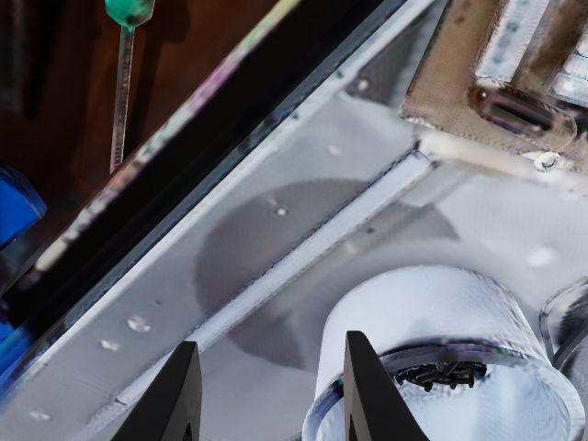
* **sensor-to-spot at pixel (4, 208) distance (meters):** 0.24
* **distance camera to the spot at pixel (567, 374) (meters):** 0.30
* **camera-to-thin grey cable at pixel (552, 302) distance (meters):** 0.27
* **Euclidean the spot at pixel (389, 410)–the green screwdriver at pixel (135, 16) (meters):** 0.15
* **the green screwdriver at pixel (135, 16) depth (from camera) (meters):** 0.21
* **deeper object, the spot at pixel (389, 410) vs the spot at pixel (542, 367):** spot at pixel (542, 367)
* **measured depth of the spot at pixel (21, 289) (meters):** 0.27
